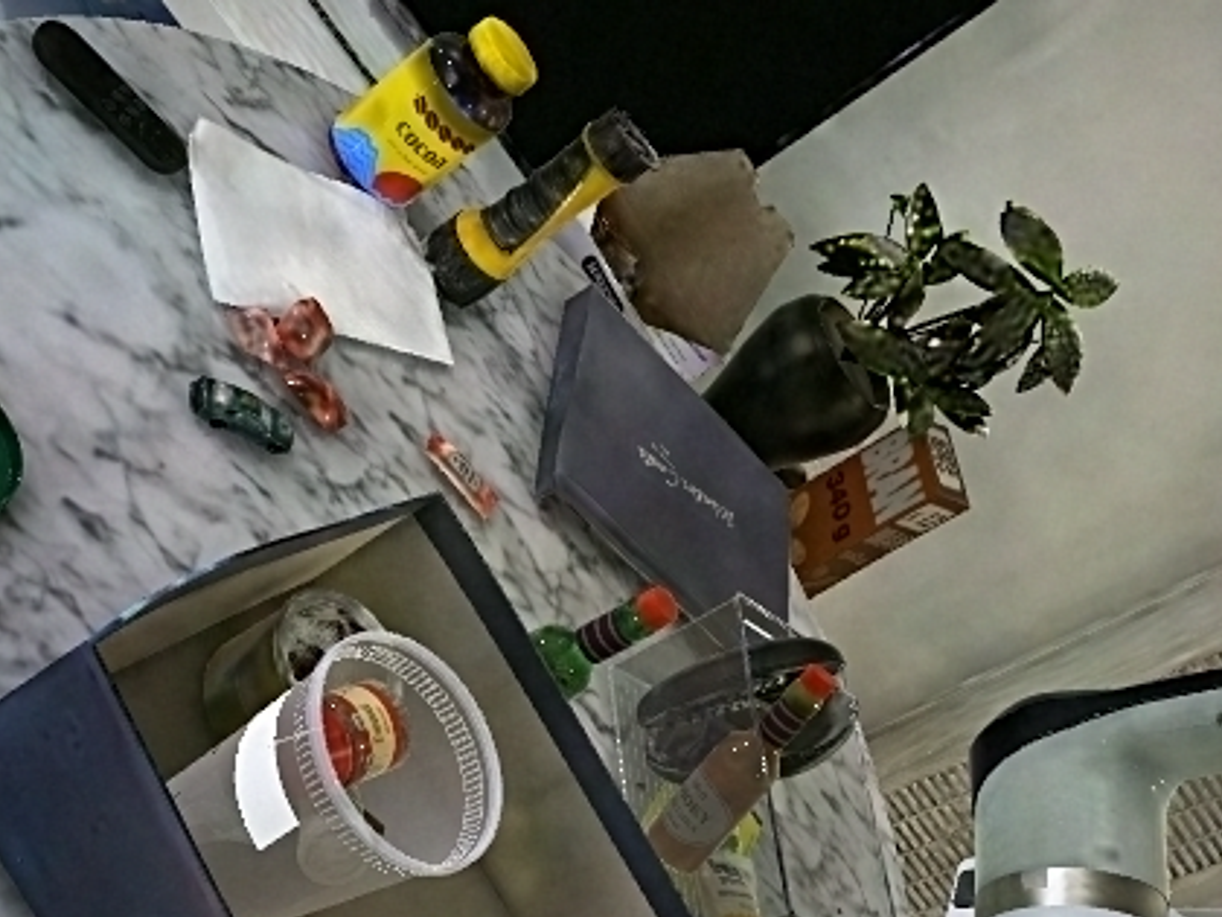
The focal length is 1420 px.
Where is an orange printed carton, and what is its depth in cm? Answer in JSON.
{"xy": [932, 490], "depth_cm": 146.1}
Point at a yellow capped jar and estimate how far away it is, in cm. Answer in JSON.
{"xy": [414, 138], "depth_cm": 106.3}
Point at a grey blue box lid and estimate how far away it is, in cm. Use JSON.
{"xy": [731, 528], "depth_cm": 132.5}
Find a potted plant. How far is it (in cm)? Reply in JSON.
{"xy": [787, 420], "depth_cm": 153.3}
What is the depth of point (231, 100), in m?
1.017
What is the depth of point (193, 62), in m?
0.999
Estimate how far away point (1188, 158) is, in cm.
170.2
